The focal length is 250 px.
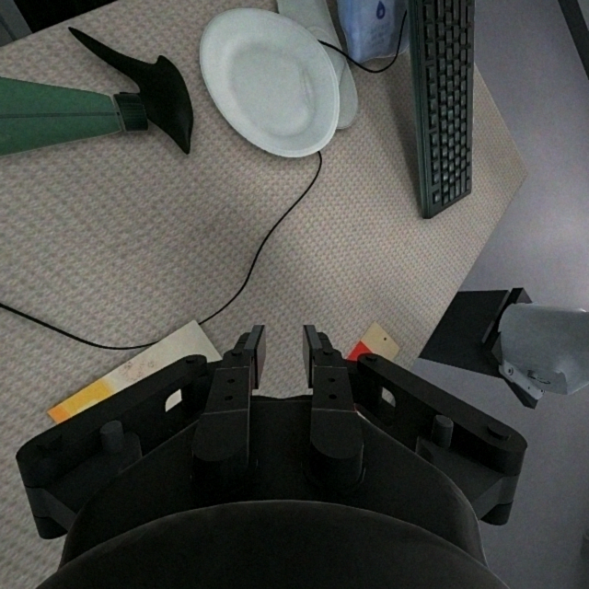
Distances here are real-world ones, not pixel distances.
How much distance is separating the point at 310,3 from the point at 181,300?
447 mm

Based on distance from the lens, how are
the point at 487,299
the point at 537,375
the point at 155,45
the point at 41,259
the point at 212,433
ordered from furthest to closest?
the point at 487,299, the point at 537,375, the point at 155,45, the point at 41,259, the point at 212,433

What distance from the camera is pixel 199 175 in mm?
297

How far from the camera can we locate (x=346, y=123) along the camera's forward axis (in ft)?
1.22

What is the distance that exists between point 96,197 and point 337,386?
1.015 feet

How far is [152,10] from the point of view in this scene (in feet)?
0.92

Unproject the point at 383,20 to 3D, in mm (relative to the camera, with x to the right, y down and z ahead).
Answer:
(121, -373, 341)

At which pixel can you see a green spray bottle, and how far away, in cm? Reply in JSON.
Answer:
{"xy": [82, 112], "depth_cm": 22.5}

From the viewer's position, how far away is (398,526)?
2.6cm

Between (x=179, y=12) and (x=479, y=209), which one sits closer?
(x=179, y=12)

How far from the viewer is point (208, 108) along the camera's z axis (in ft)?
0.99

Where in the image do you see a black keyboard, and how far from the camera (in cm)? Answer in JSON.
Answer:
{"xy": [452, 81], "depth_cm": 36.9}

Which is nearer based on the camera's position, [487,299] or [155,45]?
[155,45]

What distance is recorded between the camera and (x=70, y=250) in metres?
0.25

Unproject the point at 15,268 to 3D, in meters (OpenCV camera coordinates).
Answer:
(-0.260, -0.024, 0.233)

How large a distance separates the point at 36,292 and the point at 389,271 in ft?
1.44

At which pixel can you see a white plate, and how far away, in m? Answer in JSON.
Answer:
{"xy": [241, 47], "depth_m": 0.312}

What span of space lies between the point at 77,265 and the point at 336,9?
1.660ft

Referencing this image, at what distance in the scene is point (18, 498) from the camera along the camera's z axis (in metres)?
0.23

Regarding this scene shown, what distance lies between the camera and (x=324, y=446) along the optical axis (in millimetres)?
54
